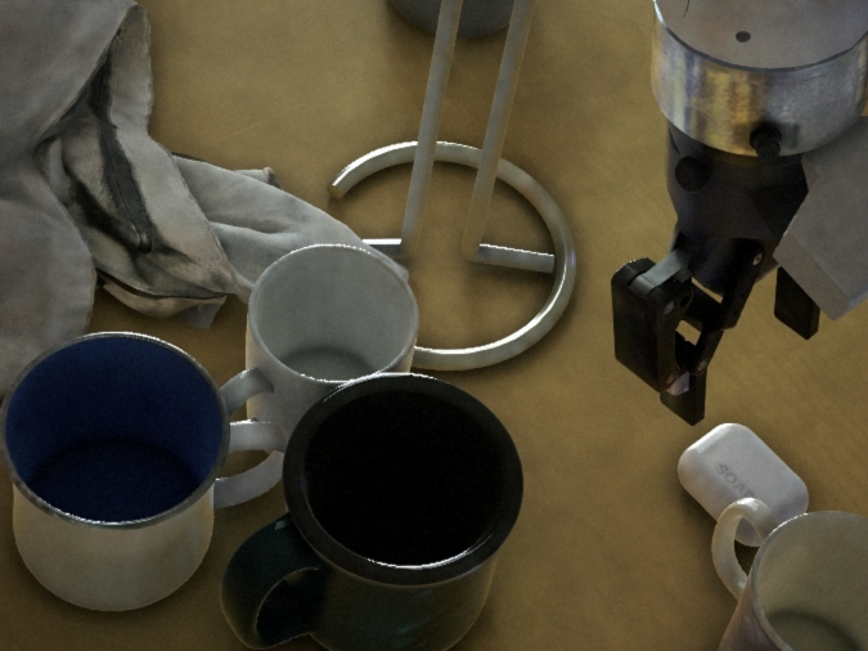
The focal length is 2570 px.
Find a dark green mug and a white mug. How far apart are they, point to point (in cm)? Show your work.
Dark green mug: at (381, 540), depth: about 117.4 cm
White mug: at (122, 484), depth: about 117.4 cm
Gap in the image plane: about 12.1 cm
Depth gap = 117.4 - 117.4 = 0.0 cm
Distance = sqrt(gap in the image plane^2 + depth gap^2) = sqrt(12.1^2 + 0.0^2) = 12.1 cm
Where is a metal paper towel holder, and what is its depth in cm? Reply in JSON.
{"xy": [479, 251], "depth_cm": 126.3}
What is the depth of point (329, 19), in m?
1.35
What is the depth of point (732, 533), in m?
1.16
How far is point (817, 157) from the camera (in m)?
1.00
